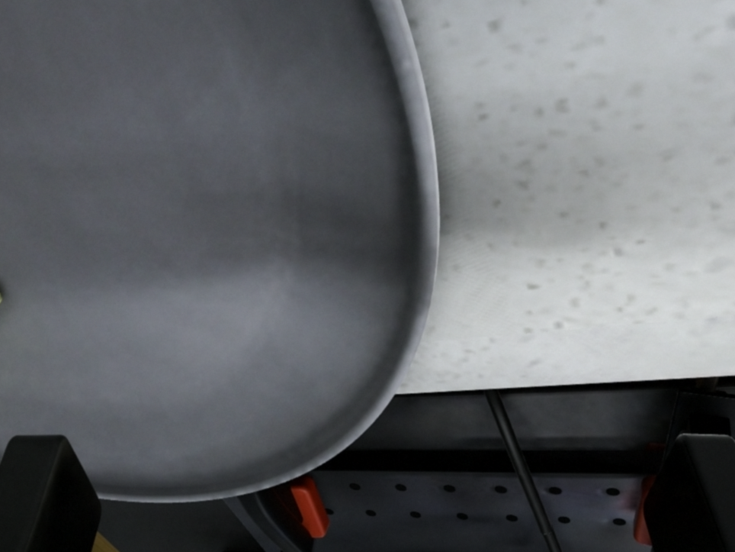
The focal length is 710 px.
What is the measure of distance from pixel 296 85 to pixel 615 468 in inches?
9.77

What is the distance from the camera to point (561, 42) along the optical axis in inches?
4.74

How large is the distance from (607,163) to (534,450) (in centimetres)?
22.5

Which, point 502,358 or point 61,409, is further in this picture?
point 61,409

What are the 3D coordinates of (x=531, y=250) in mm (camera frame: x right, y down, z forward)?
(35, -5, 152)

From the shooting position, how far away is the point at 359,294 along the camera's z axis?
0.159 metres

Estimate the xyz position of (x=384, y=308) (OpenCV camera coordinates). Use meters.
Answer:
(0.004, 0.007, 0.158)

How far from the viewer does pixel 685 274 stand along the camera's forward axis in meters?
0.147

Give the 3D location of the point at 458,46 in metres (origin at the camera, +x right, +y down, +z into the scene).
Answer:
(0.016, -0.040, 0.125)

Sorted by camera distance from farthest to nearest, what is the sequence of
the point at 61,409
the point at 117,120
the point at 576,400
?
the point at 576,400 → the point at 61,409 → the point at 117,120

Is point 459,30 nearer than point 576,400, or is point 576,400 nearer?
point 459,30

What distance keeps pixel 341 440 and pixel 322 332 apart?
31 millimetres

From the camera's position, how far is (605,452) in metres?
0.318

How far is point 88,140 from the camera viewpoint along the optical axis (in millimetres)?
153

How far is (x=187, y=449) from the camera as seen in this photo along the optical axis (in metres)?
0.225

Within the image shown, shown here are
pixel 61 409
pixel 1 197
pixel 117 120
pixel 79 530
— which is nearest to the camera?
pixel 79 530

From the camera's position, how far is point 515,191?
5.62 inches

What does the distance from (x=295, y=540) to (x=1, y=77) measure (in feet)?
0.916

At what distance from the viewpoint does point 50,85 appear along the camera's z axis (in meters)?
0.145

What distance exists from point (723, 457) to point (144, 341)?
150 mm

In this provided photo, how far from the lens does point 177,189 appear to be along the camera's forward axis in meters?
0.156

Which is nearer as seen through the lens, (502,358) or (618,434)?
(502,358)

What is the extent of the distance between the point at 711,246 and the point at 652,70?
0.133 ft
